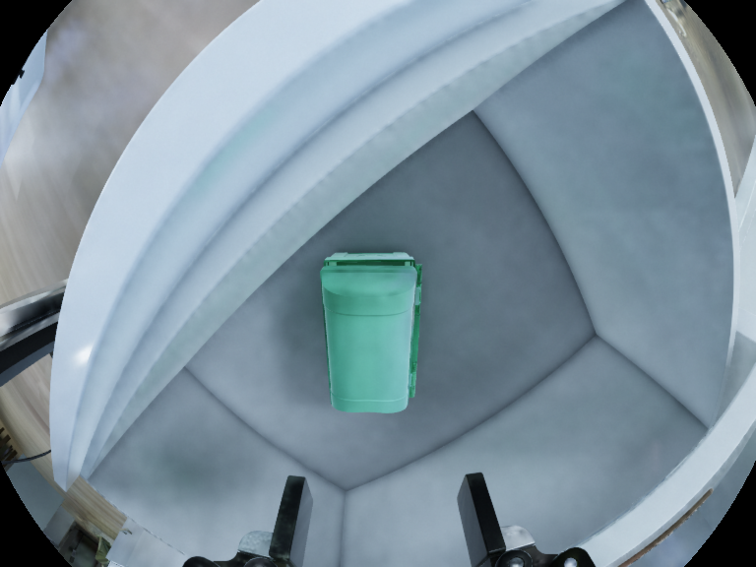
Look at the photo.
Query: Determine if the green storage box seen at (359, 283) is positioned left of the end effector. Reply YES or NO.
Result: YES.
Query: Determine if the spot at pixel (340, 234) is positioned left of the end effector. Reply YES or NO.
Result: YES.
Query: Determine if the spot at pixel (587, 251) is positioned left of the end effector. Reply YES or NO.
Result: NO.
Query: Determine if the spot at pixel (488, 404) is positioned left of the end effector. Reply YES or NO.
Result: NO.
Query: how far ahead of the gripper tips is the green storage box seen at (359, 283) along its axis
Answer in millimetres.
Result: 127 millimetres.
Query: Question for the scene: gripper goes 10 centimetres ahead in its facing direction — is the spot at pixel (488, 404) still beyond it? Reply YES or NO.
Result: YES.
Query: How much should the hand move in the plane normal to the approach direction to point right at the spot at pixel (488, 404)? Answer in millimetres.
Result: Right 146 millimetres, then down 151 millimetres.
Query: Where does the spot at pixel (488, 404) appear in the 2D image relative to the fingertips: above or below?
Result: Above.
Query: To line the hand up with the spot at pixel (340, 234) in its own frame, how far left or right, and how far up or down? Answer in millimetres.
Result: Left 40 millimetres, then up 69 millimetres.
